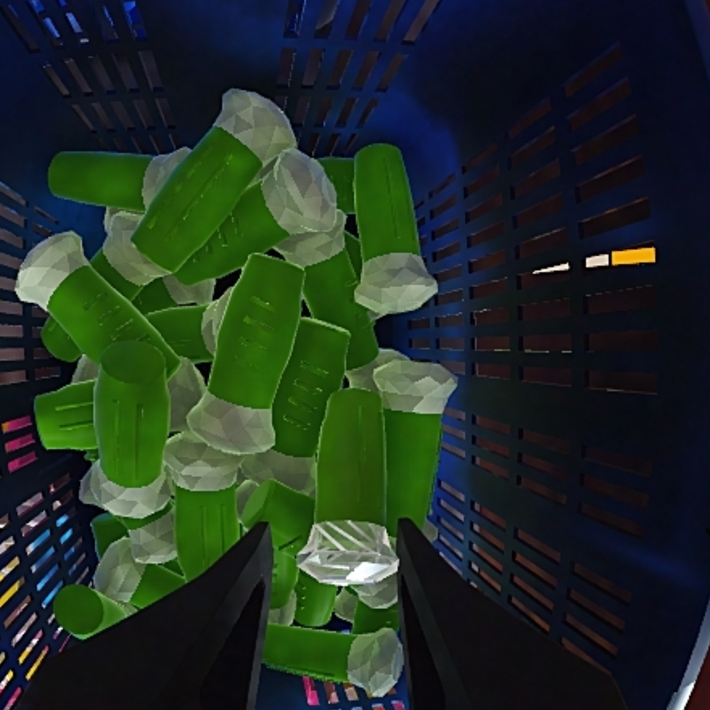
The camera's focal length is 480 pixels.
<question>What's the distance from my viewpoint to the blue basket at pixel column 462, row 81?
A. 8 centimetres B. 11 centimetres</question>
<answer>B.</answer>
<question>For this image, determine the depth of the point at column 689, row 211.
A. 17 centimetres B. 6 centimetres C. 10 centimetres D. 4 centimetres</question>
<answer>B.</answer>
<question>How much distance lies between the blue basket at pixel column 462, row 81 and the green cylinder at pixel column 179, row 227, point to point?
A. 3 centimetres B. 2 centimetres C. 9 centimetres D. 5 centimetres</question>
<answer>C.</answer>
<question>is the green cylinder at pixel column 179, row 227 further away than 7 centimetres from cam
A. No B. Yes</question>
<answer>B.</answer>
<question>Give me the range from the camera to the point at column 131, row 456.
A. 7 centimetres B. 18 centimetres C. 12 centimetres</question>
<answer>C.</answer>
<question>Tell me the distance between the camera and the point at column 211, row 52.
A. 19 centimetres B. 5 centimetres C. 10 centimetres</question>
<answer>C.</answer>
<question>What's the depth to the point at column 559, row 21?
A. 4 centimetres B. 2 centimetres C. 14 centimetres D. 8 centimetres</question>
<answer>D.</answer>
